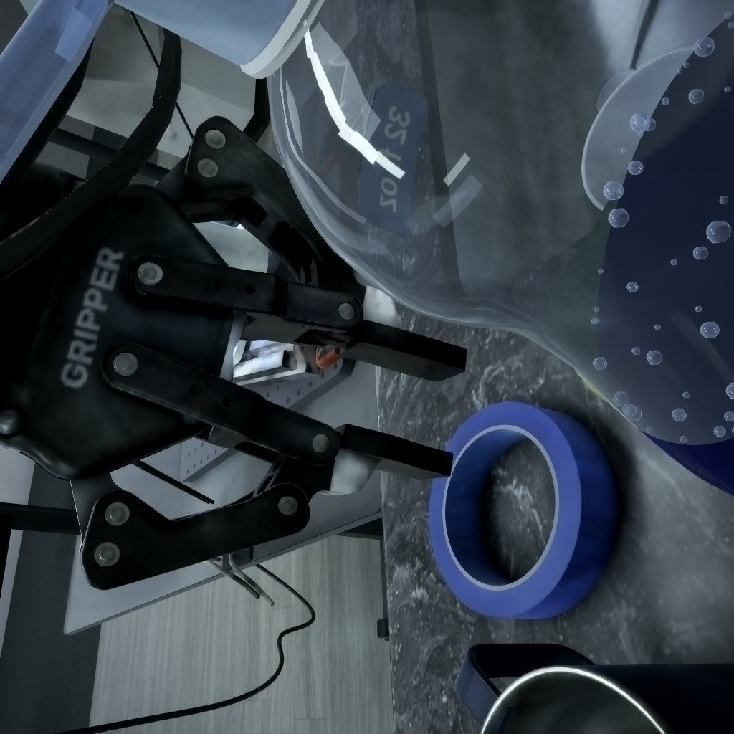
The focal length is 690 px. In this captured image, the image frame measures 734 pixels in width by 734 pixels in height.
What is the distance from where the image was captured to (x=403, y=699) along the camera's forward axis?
40.8cm

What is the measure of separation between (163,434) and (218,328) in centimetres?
3.3

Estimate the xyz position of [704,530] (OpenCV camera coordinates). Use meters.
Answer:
(0.136, 0.066, 0.280)

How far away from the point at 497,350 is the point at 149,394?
0.265m

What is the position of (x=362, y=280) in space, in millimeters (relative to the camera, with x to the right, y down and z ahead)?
(-5, -90, 722)

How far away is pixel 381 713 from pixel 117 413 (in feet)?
5.957

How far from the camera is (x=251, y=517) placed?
0.185 metres

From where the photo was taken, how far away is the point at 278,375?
768 millimetres

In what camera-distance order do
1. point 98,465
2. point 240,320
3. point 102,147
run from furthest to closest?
point 102,147
point 240,320
point 98,465

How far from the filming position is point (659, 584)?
291 mm

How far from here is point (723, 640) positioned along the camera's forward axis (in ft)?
0.868

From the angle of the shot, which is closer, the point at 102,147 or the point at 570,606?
the point at 570,606

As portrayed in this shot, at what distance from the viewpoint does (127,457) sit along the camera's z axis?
0.181m

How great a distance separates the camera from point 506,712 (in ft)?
0.743

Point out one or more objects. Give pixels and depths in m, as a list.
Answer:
- blue tape roll (480, 439): 0.368 m

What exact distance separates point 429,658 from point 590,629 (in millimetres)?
117

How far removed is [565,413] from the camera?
1.161ft

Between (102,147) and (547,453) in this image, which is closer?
(547,453)
